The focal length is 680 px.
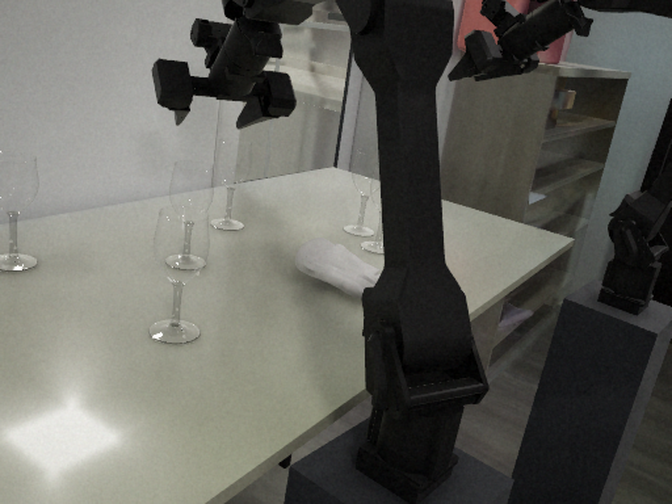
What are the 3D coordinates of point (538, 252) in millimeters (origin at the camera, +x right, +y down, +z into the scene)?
(369, 1, 1229)

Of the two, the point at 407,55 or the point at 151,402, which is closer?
the point at 407,55

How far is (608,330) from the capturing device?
1000mm

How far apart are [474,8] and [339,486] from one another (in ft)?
5.40

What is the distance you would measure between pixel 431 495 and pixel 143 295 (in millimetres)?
430

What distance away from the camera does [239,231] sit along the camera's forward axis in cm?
108.5

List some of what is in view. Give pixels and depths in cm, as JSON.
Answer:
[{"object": "white cloth", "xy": [345, 265], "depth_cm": 92.3}, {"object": "clear wine glass", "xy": [194, 181], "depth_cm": 86.2}]

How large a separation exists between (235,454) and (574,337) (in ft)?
2.14

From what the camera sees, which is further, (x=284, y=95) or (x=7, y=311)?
(x=284, y=95)

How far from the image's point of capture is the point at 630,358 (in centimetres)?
98.7

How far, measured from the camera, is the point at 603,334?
3.301 feet

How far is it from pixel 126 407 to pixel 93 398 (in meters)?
0.03

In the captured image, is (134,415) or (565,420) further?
(565,420)

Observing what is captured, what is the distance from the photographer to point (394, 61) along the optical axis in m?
0.53

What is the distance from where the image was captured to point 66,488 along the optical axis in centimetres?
49.6

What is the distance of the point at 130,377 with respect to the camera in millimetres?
646

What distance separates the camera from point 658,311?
3.419 feet

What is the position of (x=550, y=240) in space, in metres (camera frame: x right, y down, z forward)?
(0.417, -0.022, 1.314)
